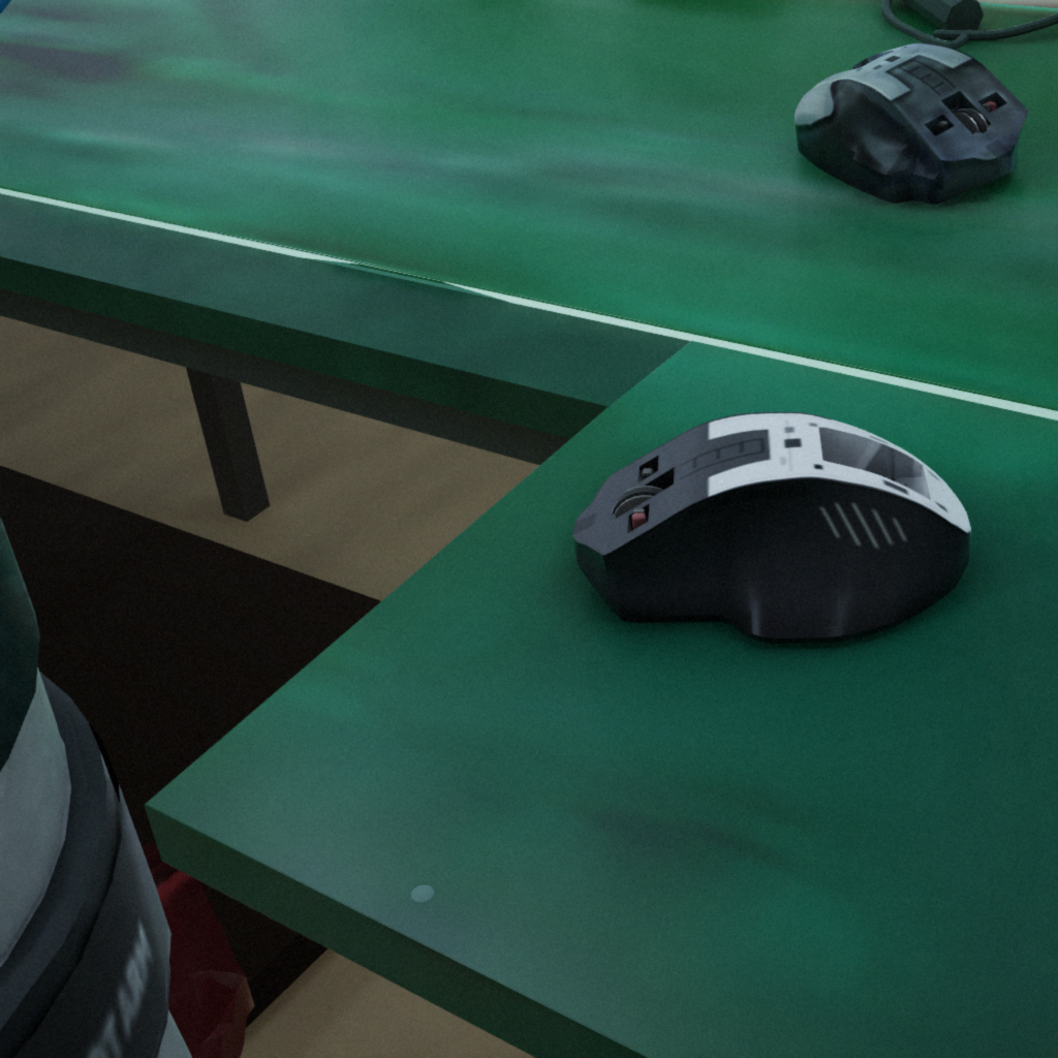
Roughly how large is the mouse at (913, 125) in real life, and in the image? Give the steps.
Actual span ≈ 8.7 cm
Edges: (818, 167), (1004, 86)
Span in the image = √((1004 - 818)² + (167 - 86)²) = 203 px
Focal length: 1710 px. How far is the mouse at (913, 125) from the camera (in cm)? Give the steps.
Distance = focal length × actual span / span in the image = 1710 × 8.7 / 203 = 73.3 cm
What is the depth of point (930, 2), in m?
0.921
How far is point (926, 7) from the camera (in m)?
0.925
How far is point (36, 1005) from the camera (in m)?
0.191
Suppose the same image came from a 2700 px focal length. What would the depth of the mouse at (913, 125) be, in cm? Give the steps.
Distance = focal length × actual span / span in the image = 2700 × 8.7 / 203 = 115.7 cm
